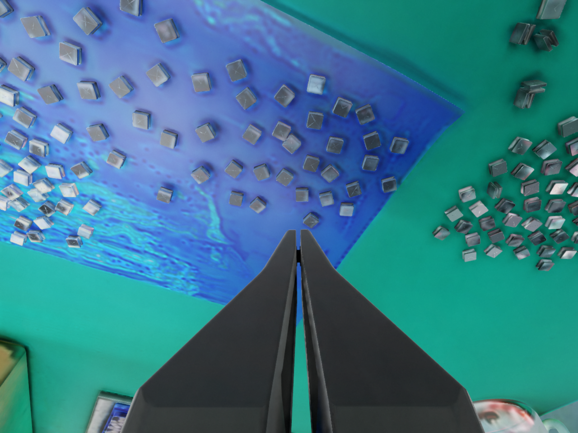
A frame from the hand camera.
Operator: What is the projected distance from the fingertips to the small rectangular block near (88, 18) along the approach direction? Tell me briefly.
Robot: 2.8 centimetres from the fingertips.
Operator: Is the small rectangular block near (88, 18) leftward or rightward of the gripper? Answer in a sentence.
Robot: I'd say left.
